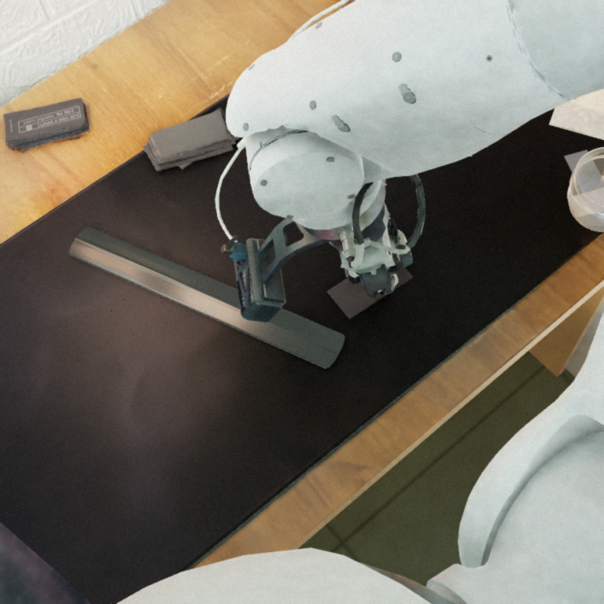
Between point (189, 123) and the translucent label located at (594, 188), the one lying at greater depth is point (189, 123).
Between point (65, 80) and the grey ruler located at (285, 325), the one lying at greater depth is point (65, 80).
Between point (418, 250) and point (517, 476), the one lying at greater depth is point (418, 250).
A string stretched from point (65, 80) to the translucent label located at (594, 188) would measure 613 mm.
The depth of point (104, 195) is 852 mm.
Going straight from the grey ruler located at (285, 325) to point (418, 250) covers 155 mm.
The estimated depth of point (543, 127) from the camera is 844 mm.
